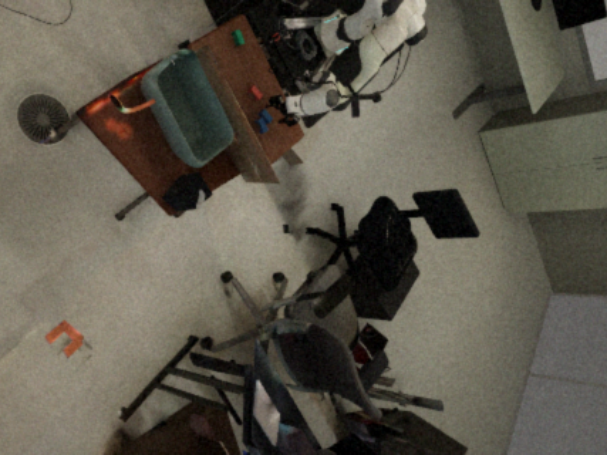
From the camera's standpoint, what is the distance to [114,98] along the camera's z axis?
6.568 feet

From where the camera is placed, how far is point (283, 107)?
2.284 m

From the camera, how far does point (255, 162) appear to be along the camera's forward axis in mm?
2313

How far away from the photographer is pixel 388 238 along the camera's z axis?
335.2cm

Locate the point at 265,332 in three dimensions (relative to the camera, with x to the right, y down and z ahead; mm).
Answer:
(-187, 509, 2695)

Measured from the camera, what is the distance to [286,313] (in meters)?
2.796

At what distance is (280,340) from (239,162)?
87.2cm

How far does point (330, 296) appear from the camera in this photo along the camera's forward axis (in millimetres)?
2571

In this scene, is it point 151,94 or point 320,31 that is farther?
point 320,31

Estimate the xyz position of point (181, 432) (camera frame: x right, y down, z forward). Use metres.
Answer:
(-0.592, 0.995, 2.673)

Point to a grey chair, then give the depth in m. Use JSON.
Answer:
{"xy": [317, 354], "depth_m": 2.470}

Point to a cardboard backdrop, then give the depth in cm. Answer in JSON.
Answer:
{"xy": [253, 161], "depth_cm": 231.5}

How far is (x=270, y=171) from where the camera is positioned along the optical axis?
2.251m

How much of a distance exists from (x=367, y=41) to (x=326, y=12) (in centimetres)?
78.3

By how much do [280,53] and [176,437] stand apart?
1877 millimetres

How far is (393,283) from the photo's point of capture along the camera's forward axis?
11.257 feet

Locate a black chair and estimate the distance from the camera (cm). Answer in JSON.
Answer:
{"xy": [452, 223], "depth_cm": 337.6}

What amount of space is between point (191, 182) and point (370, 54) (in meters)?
0.841

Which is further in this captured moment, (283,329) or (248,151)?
(283,329)

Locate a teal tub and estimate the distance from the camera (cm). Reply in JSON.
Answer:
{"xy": [171, 95], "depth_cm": 225.1}

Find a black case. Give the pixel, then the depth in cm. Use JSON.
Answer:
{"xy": [195, 186], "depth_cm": 215.6}

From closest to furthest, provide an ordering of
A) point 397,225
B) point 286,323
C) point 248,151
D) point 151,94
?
point 151,94 < point 248,151 < point 286,323 < point 397,225
